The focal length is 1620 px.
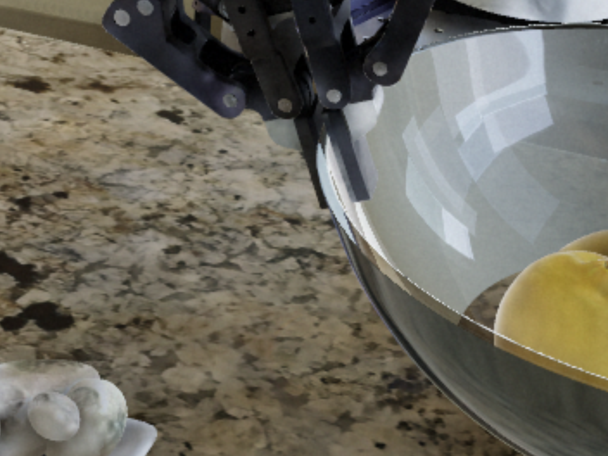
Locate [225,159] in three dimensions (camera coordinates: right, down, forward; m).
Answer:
(-0.038, -0.033, 0.788)

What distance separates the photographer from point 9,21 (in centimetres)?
110.4

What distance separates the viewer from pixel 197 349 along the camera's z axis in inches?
25.11

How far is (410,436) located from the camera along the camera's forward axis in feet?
1.961

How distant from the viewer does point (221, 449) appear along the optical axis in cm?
58.2

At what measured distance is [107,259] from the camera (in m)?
0.694

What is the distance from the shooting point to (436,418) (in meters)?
0.609

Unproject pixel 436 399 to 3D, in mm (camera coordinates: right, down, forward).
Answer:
(50, 66, 620)

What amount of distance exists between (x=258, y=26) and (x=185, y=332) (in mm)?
148

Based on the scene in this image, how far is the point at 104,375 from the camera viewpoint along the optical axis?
617 millimetres

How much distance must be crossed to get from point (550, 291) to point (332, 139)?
96 millimetres

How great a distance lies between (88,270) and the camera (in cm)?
68.5

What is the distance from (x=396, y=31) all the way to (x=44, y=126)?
30.0cm

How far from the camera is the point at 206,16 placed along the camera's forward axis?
3.433ft

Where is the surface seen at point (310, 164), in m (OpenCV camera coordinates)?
(0.002, -0.023, 0.584)
